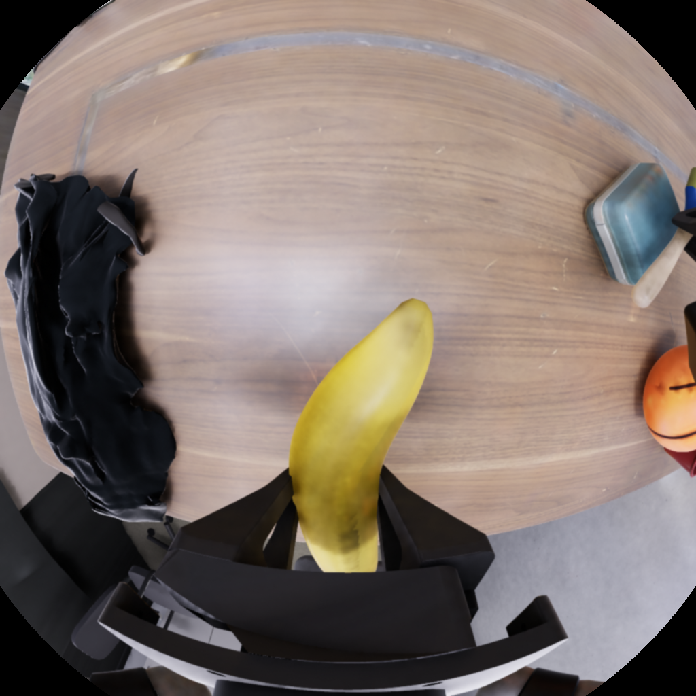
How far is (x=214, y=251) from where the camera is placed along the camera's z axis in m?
0.181

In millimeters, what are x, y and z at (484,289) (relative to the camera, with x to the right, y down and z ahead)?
(98, -41, 189)

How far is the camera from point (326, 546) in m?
0.112

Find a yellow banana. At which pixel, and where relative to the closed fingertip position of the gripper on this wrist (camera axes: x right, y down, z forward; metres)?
(353, 399), offset (0.007, -0.044, -0.040)

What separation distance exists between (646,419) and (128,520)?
0.563 m

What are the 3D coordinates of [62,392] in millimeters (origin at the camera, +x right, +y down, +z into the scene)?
(-221, 34, 145)

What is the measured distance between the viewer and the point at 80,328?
0.145 m

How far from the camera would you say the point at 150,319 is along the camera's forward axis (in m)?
0.193

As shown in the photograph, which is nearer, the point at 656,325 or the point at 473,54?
the point at 473,54

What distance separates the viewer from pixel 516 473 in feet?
0.773

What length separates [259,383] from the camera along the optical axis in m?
0.207

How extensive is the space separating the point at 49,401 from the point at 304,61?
1.051ft

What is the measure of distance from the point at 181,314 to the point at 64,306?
0.326 ft

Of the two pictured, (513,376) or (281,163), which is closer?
(281,163)

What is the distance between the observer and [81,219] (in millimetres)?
131

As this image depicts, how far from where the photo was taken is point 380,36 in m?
0.131

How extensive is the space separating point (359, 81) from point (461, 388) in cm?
24.4
